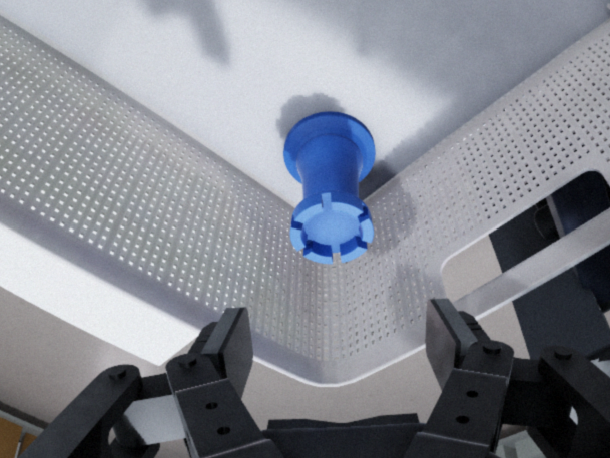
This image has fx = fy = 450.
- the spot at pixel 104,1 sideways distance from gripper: left 4.9 inches
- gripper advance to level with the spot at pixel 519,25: 4.0 inches
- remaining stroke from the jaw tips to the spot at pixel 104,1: 3.5 inches
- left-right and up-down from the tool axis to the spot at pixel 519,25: right 4.1 inches, up 5.3 inches
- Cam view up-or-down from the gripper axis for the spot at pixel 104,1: up
